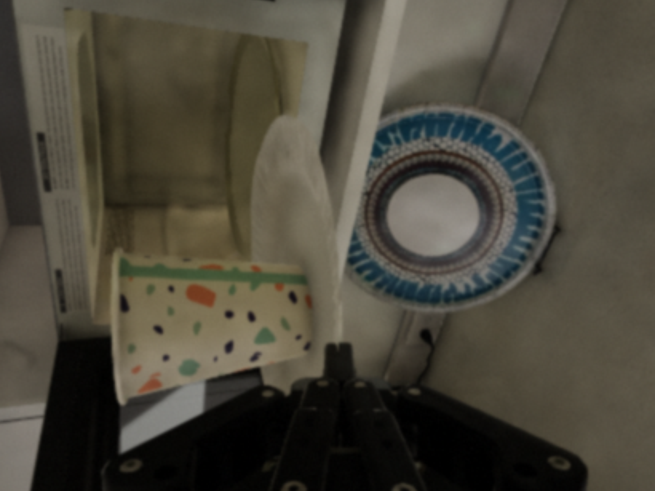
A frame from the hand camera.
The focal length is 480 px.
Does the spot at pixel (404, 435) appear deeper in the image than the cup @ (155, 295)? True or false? false
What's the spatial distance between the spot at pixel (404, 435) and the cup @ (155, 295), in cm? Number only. 15.7
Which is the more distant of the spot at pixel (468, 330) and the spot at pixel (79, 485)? spot at pixel (468, 330)
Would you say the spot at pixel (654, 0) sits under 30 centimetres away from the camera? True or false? false
